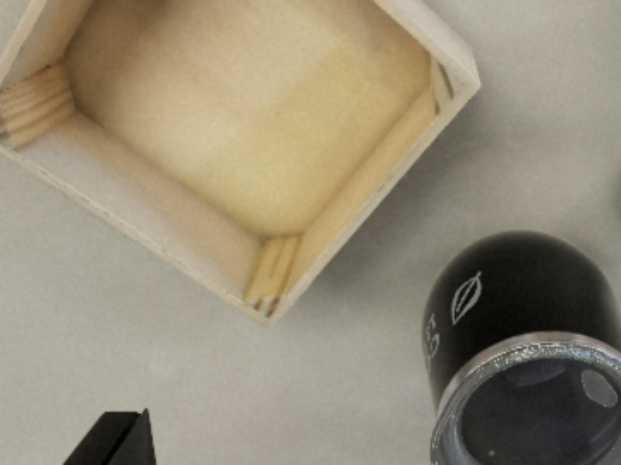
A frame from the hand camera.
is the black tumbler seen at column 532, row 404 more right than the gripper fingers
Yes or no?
Yes
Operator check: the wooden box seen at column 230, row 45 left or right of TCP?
Left
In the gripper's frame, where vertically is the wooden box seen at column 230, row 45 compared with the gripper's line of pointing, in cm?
Up: 5.0 cm
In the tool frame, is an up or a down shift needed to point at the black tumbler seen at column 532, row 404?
Down
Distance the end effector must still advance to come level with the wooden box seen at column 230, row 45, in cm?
21.6 cm
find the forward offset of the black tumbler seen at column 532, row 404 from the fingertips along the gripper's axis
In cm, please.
12.8 cm
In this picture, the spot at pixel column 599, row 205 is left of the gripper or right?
Right
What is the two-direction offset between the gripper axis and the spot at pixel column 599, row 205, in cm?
Right: 8.5 cm, then down: 2.2 cm
